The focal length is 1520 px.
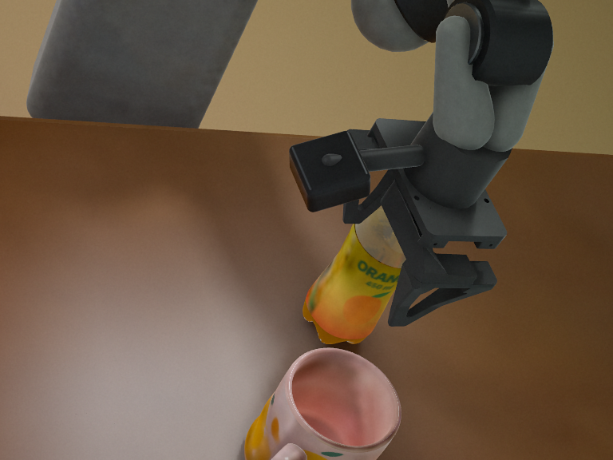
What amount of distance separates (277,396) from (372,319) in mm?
163

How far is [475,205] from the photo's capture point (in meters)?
0.997

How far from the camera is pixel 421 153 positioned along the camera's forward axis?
3.177 ft

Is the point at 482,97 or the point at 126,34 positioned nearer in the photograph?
the point at 482,97

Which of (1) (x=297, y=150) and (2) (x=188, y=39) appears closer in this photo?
(1) (x=297, y=150)

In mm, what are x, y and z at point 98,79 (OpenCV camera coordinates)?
(-200, -144, 1454)

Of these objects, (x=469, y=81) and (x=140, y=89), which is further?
(x=140, y=89)

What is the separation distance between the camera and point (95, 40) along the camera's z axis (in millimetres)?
1420

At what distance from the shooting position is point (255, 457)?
116.3 cm

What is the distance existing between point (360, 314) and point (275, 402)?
0.153m

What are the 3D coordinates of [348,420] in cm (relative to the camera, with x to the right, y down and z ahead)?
(3.3, 15.1, 120.5)

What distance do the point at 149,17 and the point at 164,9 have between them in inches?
0.71

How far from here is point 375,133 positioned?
1.011m

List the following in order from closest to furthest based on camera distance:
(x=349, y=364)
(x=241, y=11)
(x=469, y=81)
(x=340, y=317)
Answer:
1. (x=469, y=81)
2. (x=349, y=364)
3. (x=340, y=317)
4. (x=241, y=11)

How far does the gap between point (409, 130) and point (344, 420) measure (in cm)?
29.0

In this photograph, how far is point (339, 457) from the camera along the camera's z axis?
3.639 feet

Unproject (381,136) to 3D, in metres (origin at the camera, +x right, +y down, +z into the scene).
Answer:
(0.050, -0.062, 1.005)

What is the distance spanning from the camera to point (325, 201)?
944 millimetres

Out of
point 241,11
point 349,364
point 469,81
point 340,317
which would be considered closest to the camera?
point 469,81

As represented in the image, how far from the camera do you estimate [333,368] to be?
46.38 inches

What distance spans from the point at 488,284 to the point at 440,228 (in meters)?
0.059

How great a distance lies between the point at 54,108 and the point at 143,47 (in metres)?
0.120

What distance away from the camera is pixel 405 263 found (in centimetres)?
97.6
